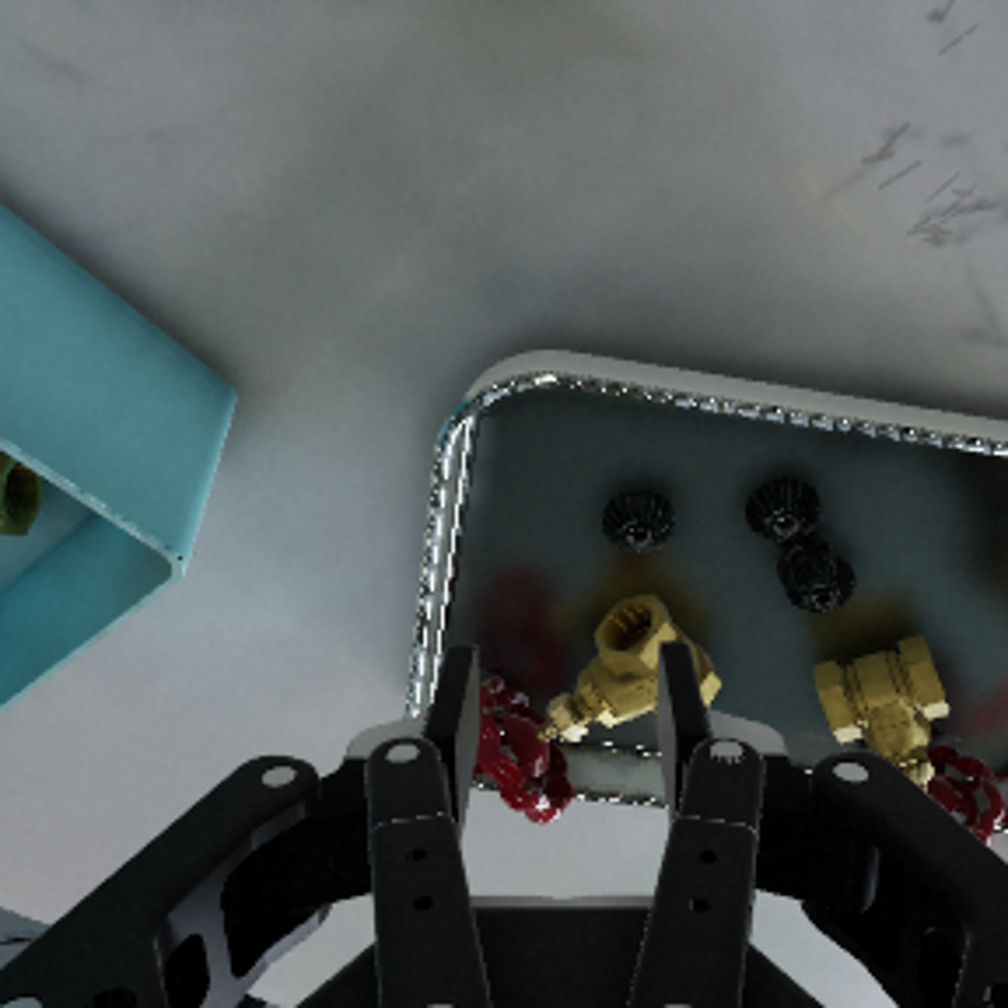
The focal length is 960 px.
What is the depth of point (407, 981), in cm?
10.6
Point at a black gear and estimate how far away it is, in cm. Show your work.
Position in the image: (768, 502)
Edge pixels: (745, 516), (818, 502)
Apparent span = √((818 - 745)² + (516 - 502)²) = 74 px
Real span ≈ 2.0 cm
Depth = focal length · real span / apparent span = 960 · 2.0 / 74 = 25.9 cm
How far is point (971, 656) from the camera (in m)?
0.320
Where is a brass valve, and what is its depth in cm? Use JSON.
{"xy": [890, 726], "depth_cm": 30.3}
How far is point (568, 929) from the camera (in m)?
0.122
